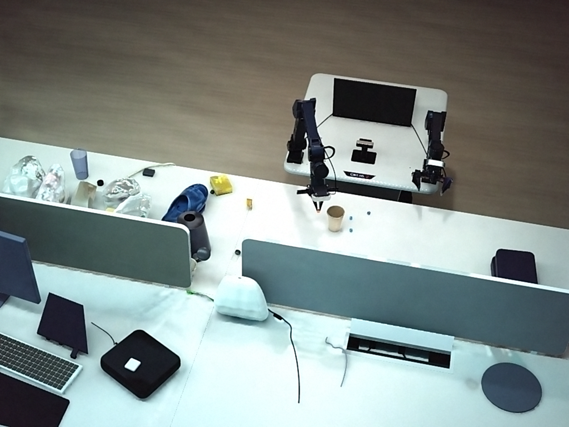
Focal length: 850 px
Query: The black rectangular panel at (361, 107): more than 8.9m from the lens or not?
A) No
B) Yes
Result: A)
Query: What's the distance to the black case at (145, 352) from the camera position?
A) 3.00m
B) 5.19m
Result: A)
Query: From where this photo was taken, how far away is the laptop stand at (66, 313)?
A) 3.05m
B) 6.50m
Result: A)
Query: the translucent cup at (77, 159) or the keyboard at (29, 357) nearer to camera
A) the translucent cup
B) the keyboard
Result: B)
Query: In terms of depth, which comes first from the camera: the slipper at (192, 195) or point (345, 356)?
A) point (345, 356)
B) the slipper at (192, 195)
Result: A)
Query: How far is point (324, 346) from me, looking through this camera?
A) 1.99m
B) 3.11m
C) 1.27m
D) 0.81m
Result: B)
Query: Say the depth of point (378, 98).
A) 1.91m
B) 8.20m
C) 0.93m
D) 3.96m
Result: D)
